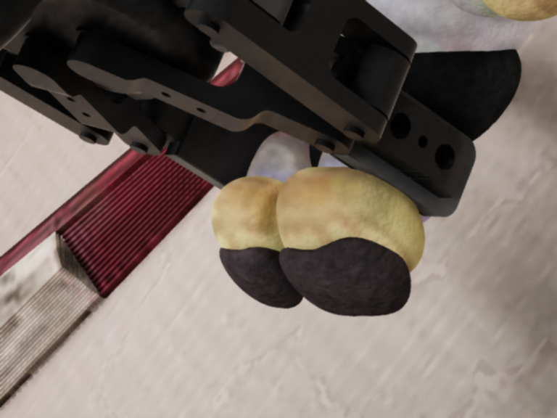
Give me the depth of point (329,346). Reply in plain English.
The camera sees point (329,346) at a depth of 23.6 inches.
Looking at this photo, what's the depth of point (551,47)? Reply in plain English.
The distance between the lens and point (551,47) is 23.1 inches.
Depth reading at point (366,225)? Reply in plain English.
Looking through the camera, point (366,225) is about 17.3 inches away.
